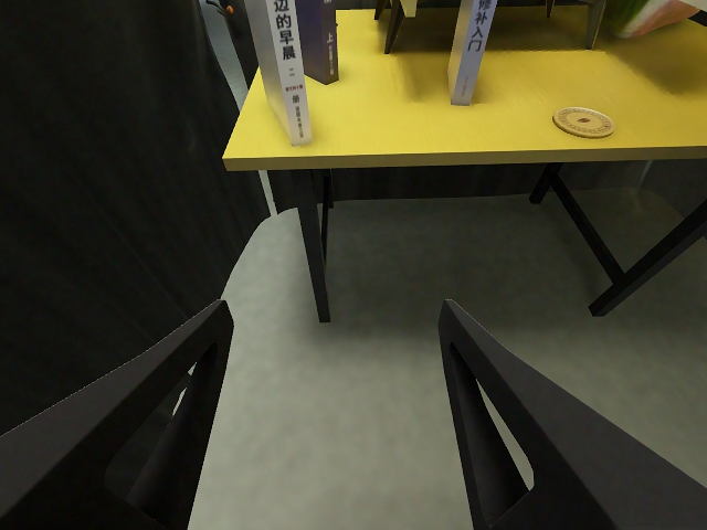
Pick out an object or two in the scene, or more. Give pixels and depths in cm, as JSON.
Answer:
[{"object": "white book", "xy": [277, 16], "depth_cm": 39.7}, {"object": "round brown cork coaster", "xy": [572, 117], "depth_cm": 57.3}, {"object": "grey blue book", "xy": [462, 61], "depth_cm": 55.8}]

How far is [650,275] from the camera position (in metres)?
0.965

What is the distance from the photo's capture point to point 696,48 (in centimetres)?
78.7

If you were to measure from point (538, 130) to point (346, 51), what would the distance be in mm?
509

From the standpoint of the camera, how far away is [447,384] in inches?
4.31

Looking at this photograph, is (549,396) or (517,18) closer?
(549,396)

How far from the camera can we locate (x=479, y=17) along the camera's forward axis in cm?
50.8

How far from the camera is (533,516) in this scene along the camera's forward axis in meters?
0.062

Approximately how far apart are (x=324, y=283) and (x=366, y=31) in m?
0.713

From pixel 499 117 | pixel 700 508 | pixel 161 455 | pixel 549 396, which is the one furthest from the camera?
pixel 499 117

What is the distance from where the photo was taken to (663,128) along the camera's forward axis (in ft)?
1.834

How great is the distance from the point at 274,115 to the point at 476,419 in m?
0.627

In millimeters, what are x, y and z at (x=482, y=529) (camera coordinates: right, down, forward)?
(34, 71, 86)

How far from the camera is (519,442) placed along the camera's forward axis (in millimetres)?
66

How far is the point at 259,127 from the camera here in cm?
57.4

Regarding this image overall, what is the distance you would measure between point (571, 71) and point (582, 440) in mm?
914

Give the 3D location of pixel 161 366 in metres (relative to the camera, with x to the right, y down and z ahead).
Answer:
(-0.046, 0.024, 0.077)

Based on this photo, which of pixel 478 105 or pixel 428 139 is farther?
pixel 478 105
